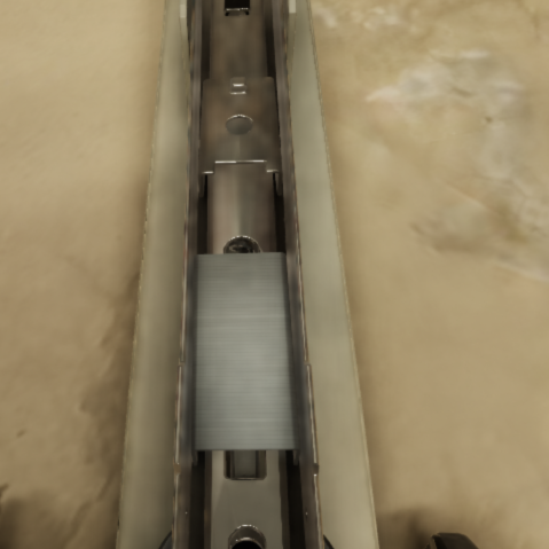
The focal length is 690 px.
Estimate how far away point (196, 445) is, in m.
0.081
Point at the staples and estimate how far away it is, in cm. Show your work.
Pixel: (252, 329)
Edges: (192, 358), (293, 358)
Span in the image = 293 - 192 = 101 px
True span ≈ 1.3 cm
Distance from the camera = focal length * true span / span in the image = 690 * 1.3 / 101 = 8.9 cm
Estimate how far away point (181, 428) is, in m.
0.076
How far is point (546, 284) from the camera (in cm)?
12.1
